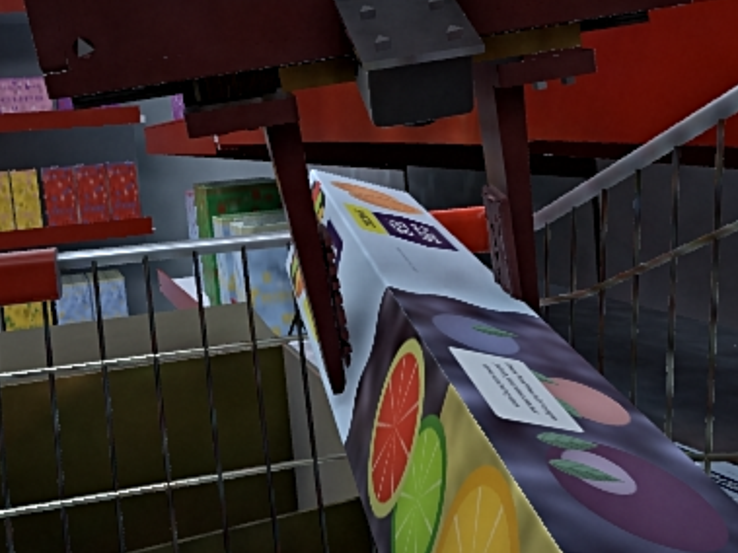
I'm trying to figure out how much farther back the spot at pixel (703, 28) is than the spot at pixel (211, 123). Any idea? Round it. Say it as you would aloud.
Fourteen centimetres.
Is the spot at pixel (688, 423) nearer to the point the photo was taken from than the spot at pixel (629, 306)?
Yep.
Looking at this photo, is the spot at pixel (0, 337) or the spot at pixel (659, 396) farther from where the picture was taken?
The spot at pixel (0, 337).
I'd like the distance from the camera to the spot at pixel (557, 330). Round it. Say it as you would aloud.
One hundred fifty-three centimetres.
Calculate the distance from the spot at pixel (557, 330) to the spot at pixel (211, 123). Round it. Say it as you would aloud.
One hundred thirty-one centimetres.
